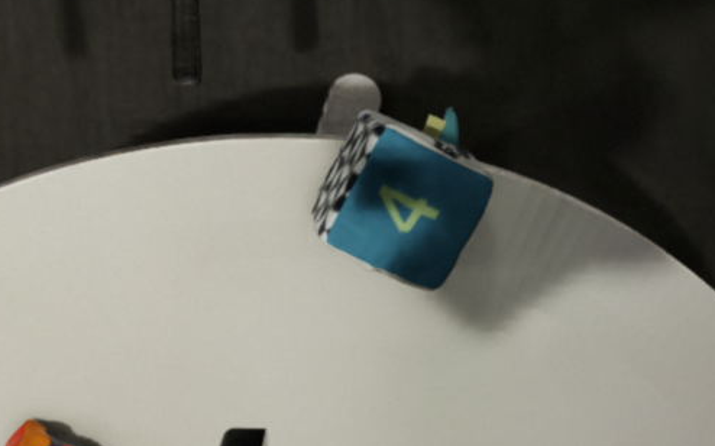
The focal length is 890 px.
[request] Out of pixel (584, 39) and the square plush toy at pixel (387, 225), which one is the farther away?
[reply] Pixel (584, 39).
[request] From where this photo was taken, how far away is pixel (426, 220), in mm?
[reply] About 518 millimetres.
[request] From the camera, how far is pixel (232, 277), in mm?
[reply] About 596 millimetres.
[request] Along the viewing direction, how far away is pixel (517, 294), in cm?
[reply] About 62.5 centimetres.
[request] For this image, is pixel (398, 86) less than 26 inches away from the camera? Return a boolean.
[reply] False
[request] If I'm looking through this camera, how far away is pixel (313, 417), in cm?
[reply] About 62.9 centimetres.
